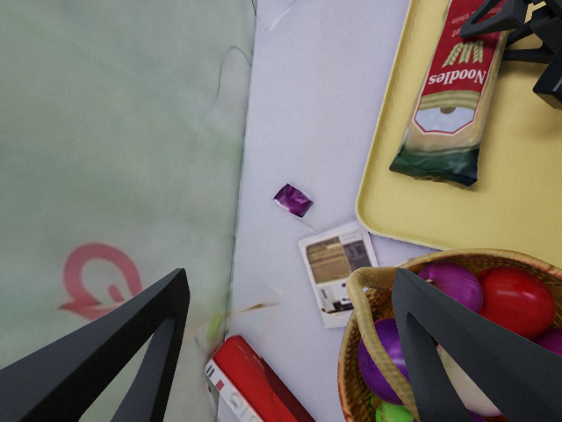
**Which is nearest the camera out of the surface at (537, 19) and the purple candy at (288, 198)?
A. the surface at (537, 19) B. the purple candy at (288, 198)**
A

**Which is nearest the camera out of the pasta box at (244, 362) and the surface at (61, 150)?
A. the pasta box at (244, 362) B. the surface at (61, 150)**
B

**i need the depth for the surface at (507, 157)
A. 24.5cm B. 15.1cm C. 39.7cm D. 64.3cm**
C

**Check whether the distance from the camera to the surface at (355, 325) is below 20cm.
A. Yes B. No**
B

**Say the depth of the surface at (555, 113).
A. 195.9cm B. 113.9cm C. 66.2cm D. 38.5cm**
D

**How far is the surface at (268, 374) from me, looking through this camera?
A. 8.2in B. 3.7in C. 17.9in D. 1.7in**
C

